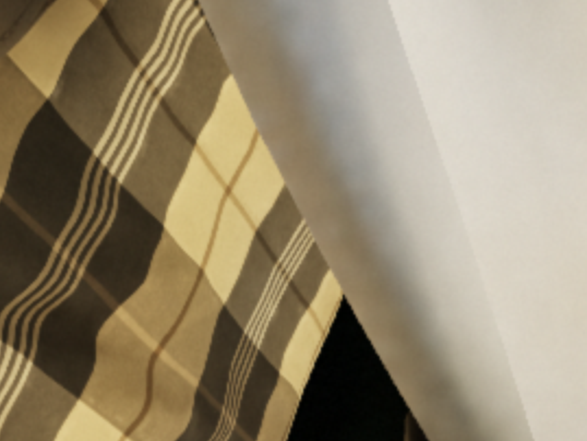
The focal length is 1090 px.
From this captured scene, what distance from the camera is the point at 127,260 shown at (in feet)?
2.684

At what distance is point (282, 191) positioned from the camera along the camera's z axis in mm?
1026

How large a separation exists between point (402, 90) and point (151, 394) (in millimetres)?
777

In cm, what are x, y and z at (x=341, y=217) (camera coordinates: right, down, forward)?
(0.5, 0.0, 12.0)

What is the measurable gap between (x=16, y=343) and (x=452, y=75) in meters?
0.653

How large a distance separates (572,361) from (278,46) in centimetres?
4.7

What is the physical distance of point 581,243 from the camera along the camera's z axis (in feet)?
0.381

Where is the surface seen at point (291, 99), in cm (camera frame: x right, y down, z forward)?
(0.0, -1.3, 12.3)

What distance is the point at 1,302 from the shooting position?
721 mm

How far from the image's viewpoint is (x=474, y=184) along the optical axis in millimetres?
117

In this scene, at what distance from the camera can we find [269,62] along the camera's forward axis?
125 mm

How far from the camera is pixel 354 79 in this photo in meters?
0.119

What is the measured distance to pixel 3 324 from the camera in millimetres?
727

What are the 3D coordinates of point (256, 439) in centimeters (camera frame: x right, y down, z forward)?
(-3.6, 21.6, 107.2)

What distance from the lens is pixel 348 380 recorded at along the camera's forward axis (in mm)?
1763
